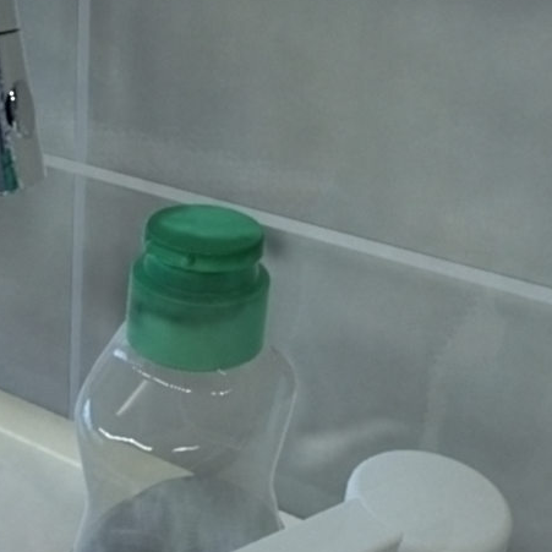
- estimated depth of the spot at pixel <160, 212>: 20 cm
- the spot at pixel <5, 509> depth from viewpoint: 34 cm
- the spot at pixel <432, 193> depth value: 24 cm
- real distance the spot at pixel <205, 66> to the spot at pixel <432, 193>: 7 cm
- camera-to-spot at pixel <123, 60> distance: 27 cm
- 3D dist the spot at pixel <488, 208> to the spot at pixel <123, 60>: 11 cm
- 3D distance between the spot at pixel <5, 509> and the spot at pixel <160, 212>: 18 cm
